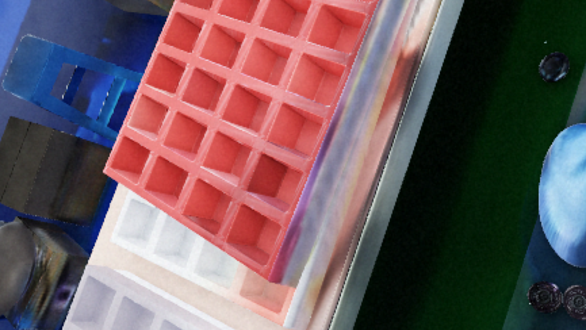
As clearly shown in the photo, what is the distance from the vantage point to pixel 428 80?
0.702m

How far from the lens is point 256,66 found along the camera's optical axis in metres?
0.723

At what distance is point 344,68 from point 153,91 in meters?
0.267

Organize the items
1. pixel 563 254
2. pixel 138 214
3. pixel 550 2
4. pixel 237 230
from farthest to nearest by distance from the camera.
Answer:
pixel 550 2, pixel 563 254, pixel 138 214, pixel 237 230

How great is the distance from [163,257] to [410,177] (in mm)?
550

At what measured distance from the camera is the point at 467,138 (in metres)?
1.128

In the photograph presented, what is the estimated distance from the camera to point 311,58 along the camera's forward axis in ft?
2.190

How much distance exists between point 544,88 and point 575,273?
1.023ft

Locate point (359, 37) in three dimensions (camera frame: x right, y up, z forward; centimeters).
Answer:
(6.4, 12.3, 62.2)

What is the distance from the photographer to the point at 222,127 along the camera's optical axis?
0.703 metres

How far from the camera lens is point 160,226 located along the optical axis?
786mm

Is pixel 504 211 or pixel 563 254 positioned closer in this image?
pixel 563 254

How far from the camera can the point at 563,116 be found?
1034mm

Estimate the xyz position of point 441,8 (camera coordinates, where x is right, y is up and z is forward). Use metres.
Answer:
(0.160, 0.168, 0.690)

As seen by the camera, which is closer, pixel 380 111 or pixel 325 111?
pixel 325 111

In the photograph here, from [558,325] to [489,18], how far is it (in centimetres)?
55.1

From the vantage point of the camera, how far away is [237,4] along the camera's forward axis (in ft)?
2.544
